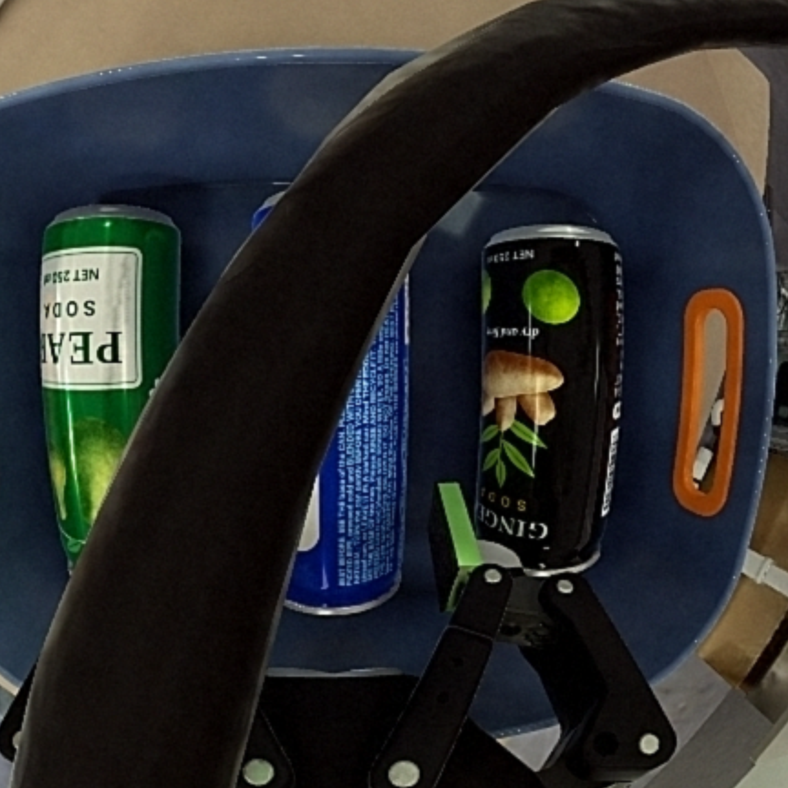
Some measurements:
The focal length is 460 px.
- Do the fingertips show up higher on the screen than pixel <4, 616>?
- Yes.
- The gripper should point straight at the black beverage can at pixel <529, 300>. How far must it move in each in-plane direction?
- Adjust 6.1 cm to the right and 6.9 cm up.
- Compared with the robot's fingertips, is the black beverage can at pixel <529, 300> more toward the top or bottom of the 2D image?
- The black beverage can at pixel <529, 300> is closer to the top edge than the robot's fingertips.
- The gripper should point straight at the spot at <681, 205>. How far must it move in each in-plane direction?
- Adjust 12.5 cm to the right and 10.5 cm up.
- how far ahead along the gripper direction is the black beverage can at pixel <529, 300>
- Close to 0.7 cm.
